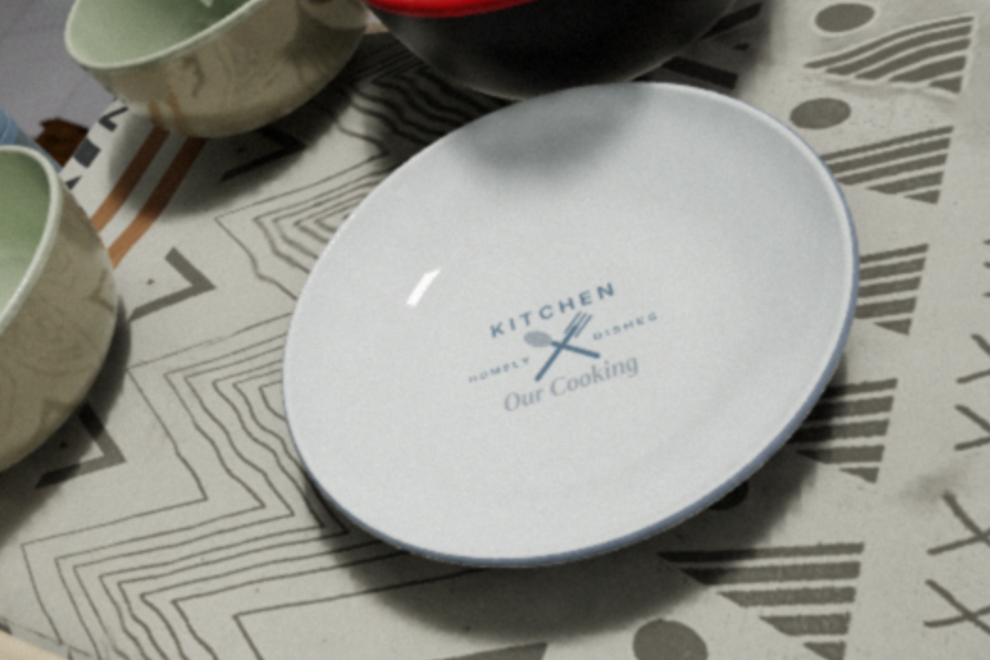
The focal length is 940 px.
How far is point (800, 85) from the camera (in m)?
0.309
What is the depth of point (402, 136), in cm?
39.2
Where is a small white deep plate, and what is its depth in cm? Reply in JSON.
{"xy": [487, 315], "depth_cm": 30.7}
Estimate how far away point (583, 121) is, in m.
0.313
